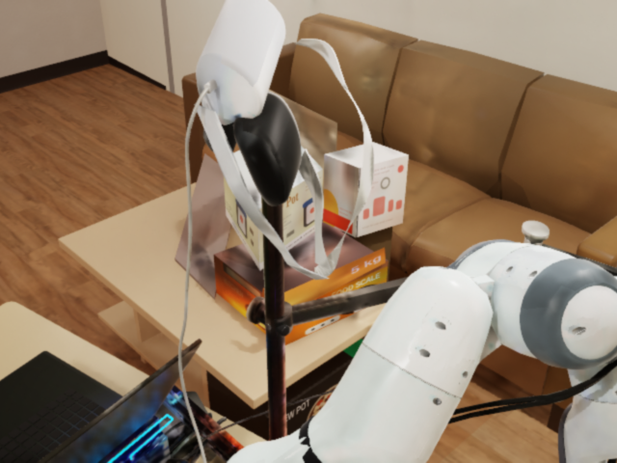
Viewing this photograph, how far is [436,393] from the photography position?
67.9cm

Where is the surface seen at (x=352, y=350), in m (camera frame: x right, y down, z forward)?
(0.133, 0.363, 2.229)

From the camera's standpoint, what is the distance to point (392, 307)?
0.712 m

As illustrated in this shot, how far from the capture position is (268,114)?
0.808m

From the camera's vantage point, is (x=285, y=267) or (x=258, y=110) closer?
(x=258, y=110)

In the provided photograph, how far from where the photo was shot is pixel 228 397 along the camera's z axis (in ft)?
6.994

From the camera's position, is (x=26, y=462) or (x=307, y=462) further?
(x=26, y=462)

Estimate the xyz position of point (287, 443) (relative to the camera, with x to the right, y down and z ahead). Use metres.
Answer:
(-0.021, 0.212, 0.730)

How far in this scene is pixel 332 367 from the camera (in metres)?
2.165

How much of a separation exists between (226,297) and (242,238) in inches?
7.26

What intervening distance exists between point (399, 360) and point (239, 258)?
1493 millimetres

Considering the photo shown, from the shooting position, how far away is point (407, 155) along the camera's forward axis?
218.6 centimetres

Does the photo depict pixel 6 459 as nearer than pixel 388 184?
Yes

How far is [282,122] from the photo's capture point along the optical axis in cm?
81.0

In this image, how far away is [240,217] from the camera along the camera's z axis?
2.177 metres

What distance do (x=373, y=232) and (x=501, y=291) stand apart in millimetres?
1619

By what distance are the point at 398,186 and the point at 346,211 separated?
0.176 metres

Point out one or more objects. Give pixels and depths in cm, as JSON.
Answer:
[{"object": "headset", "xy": [227, 61], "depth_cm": 80.8}]
